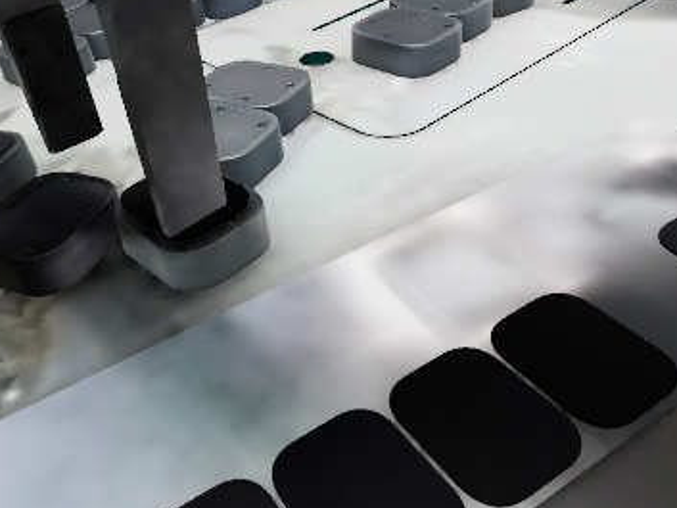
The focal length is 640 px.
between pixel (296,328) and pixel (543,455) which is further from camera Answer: pixel (296,328)
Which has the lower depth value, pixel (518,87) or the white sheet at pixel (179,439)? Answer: white sheet at pixel (179,439)
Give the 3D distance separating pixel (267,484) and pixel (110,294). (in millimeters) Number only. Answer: 113
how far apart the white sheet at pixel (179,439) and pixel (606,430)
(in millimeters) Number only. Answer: 130
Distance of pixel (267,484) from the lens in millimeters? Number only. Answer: 187
